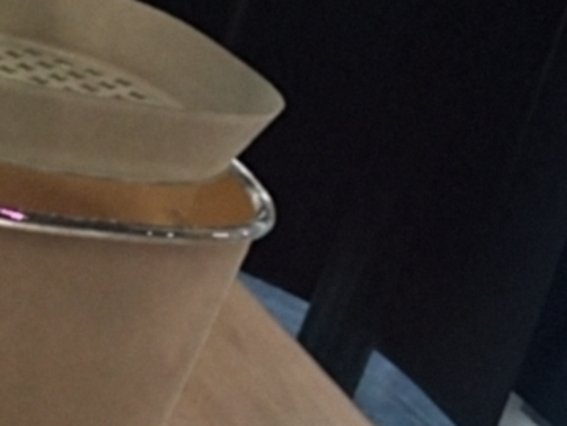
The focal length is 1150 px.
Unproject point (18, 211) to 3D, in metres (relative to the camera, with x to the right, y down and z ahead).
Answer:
(-0.068, 0.000, 0.291)

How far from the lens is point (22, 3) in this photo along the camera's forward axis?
0.407m

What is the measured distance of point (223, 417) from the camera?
0.496m

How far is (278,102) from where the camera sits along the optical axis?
1.151 feet

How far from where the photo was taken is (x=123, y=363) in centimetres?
33.4

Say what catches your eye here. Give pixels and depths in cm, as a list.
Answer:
- cream perforated strainer tray [132,120]: 29.9 cm

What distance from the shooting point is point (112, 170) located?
1.008ft

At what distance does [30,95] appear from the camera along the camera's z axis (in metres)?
0.282

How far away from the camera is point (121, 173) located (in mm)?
310

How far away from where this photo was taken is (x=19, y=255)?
0.299m

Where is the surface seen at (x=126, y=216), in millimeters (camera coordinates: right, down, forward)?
(-60, 1, 436)
